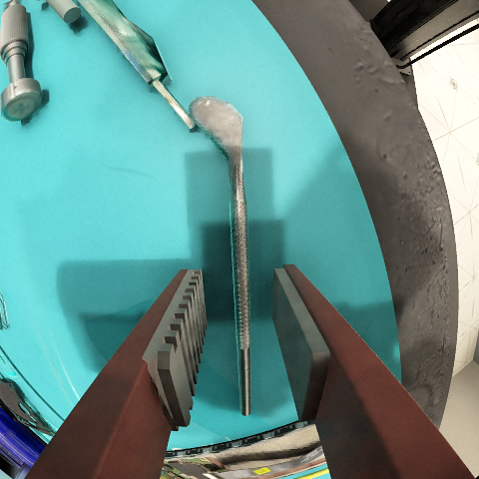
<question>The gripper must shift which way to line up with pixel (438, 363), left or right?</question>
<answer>Right</answer>
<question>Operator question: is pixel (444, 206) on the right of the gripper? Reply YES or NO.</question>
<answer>YES</answer>
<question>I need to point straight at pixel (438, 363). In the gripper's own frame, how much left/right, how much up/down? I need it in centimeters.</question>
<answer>13.2cm right, 6.8cm down</answer>
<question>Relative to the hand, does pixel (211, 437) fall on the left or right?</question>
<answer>Left</answer>
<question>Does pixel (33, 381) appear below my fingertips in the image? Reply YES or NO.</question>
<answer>YES</answer>
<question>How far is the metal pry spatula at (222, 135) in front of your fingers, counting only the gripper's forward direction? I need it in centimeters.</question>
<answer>Roughly 0.8cm</answer>
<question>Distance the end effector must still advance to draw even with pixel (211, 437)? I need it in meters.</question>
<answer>Roughly 0.013m</answer>
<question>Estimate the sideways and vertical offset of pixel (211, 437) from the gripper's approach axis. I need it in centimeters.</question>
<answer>1.5cm left, 10.4cm down</answer>
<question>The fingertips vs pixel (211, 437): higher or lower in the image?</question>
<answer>Higher</answer>
